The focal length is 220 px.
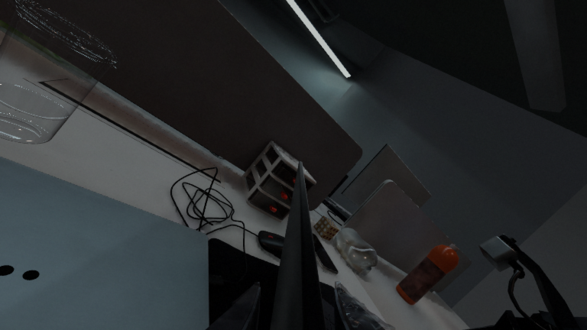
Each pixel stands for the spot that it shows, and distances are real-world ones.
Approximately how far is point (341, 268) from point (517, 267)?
19.94 inches

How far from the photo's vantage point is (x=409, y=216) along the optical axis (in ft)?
3.555

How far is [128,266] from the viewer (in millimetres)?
213

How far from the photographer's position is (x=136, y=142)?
0.448 m

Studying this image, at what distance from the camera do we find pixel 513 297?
185mm

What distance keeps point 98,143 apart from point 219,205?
0.235 metres

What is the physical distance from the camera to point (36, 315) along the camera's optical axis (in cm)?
14.6

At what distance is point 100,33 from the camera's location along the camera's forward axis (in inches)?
18.84

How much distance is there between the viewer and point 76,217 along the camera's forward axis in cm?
21.7

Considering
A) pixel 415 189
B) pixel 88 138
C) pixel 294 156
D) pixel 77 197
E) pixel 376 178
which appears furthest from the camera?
pixel 415 189

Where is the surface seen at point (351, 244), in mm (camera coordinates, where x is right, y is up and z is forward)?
(213, -288, 791)

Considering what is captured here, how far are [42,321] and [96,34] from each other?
1.892ft

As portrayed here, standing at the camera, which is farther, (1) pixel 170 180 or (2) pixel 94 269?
(1) pixel 170 180

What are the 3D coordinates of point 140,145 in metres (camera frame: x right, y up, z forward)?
(-0.316, 0.040, 0.449)

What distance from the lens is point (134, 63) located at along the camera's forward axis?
51.8 centimetres

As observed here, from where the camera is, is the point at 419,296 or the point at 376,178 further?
the point at 376,178

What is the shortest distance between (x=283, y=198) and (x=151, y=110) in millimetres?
413

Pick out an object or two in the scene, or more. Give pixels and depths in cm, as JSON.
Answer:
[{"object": "laptop", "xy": [303, 279], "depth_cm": 6.0}, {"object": "orange bottle", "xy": [416, 283], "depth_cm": 87.4}, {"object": "puzzle cube", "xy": [327, 231], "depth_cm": 78.9}]
